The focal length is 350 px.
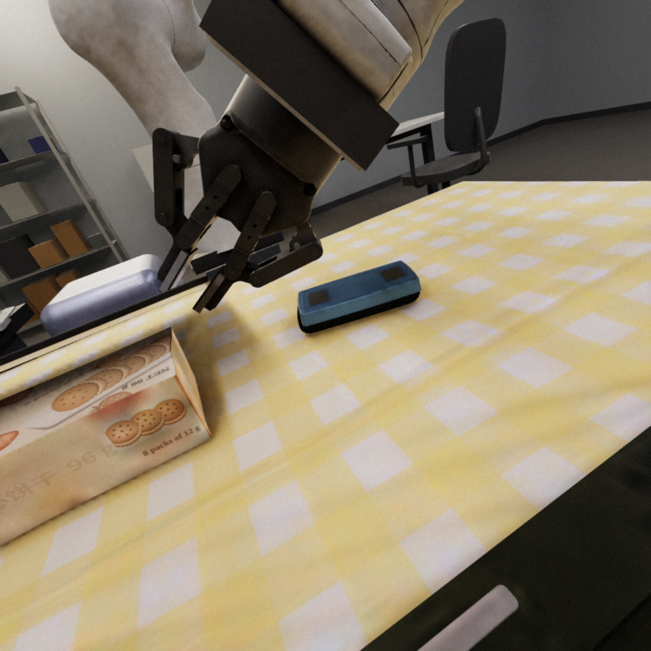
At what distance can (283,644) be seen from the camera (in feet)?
0.406

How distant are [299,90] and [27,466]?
240 millimetres

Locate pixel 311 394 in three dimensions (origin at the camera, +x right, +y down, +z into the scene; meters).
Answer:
(-0.009, 0.048, 0.240)

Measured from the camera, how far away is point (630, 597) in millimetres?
98

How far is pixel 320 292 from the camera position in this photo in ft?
1.070

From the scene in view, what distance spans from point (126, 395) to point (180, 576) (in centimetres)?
9.9

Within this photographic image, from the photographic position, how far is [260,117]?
194 millimetres

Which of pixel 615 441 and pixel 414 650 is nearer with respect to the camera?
pixel 414 650

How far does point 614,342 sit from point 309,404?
186mm

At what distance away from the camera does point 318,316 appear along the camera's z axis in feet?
0.979

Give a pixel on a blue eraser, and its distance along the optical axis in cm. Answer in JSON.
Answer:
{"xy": [363, 289], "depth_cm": 30.5}

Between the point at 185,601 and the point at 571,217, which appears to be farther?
the point at 571,217

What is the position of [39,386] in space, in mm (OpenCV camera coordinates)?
(-204, 44, 248)

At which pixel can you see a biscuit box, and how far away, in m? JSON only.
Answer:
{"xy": [107, 413], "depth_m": 0.200}

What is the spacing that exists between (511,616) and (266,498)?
0.113 metres

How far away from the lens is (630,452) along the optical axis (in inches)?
5.16

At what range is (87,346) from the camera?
45.1 cm

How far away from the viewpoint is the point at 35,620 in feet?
0.514

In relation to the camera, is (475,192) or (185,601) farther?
(475,192)
